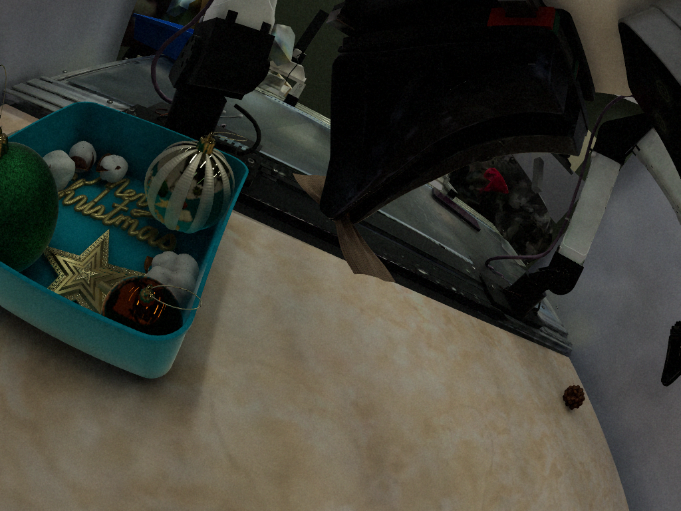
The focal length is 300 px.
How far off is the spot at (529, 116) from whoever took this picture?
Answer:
8.8 centimetres
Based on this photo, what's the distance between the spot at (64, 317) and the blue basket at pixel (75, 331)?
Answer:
1.0 centimetres
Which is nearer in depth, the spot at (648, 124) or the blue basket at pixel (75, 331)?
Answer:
the blue basket at pixel (75, 331)
